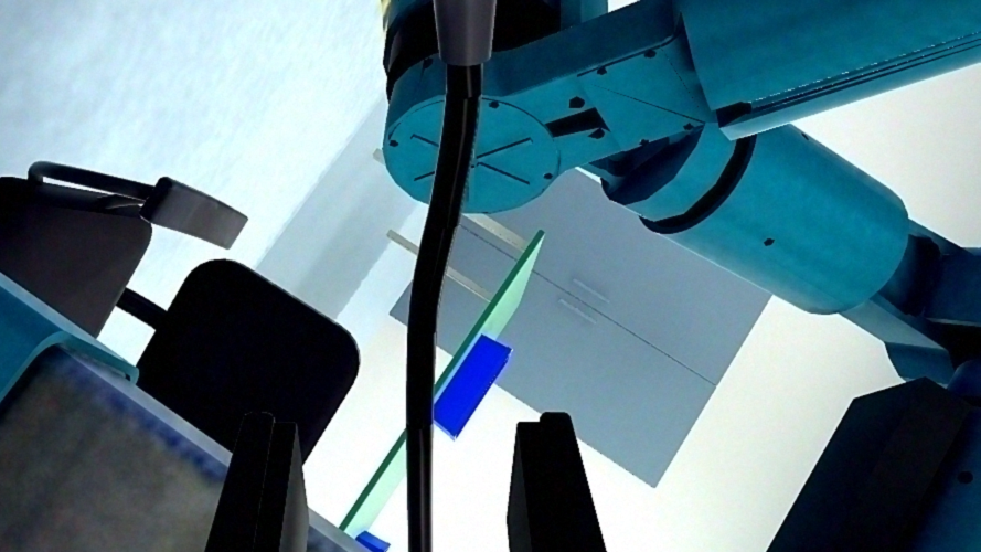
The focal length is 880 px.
**Question:** How far should the hand move laterally to line up with the surface at <917, 462>? I need it in inches. Use signs: + is right.
**Answer:** 10.0

**Question:** fingertips to the surface at <917, 462>, forward component along the tool axis only? I need it in inches.
**Answer:** 8.1

**Question:** How far am I from the surface at <423, 135>, measured at the fingertips? I need it in inches.
**Answer:** 9.6

